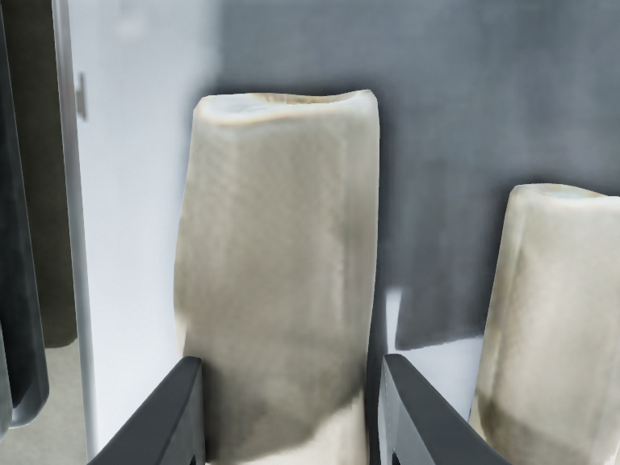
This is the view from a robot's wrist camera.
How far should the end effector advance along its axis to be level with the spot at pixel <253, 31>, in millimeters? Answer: 24 millimeters
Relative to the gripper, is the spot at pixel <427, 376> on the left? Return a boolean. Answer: false
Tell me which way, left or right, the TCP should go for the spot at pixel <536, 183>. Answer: right
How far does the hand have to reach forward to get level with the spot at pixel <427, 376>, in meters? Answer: 0.009 meters
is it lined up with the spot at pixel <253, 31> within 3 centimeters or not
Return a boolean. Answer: false
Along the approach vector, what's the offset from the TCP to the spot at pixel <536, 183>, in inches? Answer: 0.7 inches
